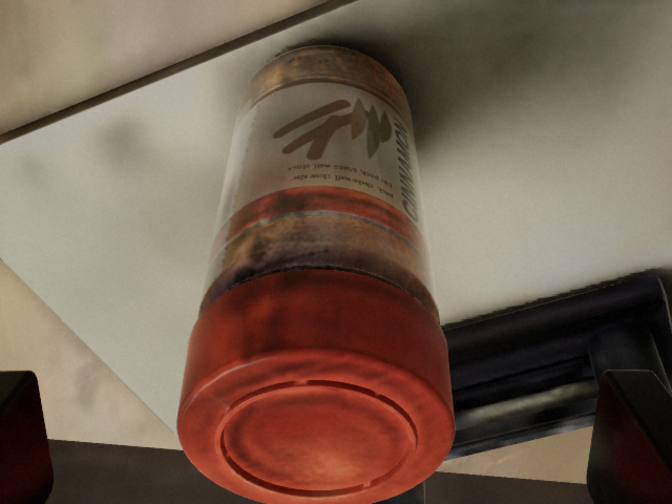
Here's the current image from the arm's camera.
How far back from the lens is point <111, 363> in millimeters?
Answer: 307 millimeters
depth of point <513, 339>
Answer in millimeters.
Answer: 273 millimeters
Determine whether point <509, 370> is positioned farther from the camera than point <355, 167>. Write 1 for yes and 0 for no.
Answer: 1
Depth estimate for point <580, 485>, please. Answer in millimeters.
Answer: 628 millimeters
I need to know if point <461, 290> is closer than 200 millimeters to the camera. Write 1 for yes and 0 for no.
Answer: 0
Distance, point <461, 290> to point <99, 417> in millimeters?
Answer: 186 millimeters
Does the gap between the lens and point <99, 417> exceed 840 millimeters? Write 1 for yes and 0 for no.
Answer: 0
